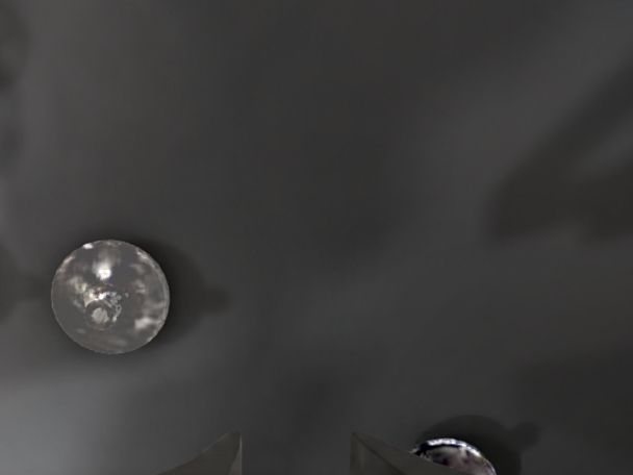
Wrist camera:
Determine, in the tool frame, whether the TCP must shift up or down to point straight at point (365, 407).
Move the gripper down.

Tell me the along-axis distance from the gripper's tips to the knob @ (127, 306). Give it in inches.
The knob @ (127, 306) is 1.6in ahead.

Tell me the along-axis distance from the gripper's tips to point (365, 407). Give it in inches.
Point (365, 407) is 2.0in ahead.

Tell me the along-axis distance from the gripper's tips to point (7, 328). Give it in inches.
Point (7, 328) is 2.0in ahead.

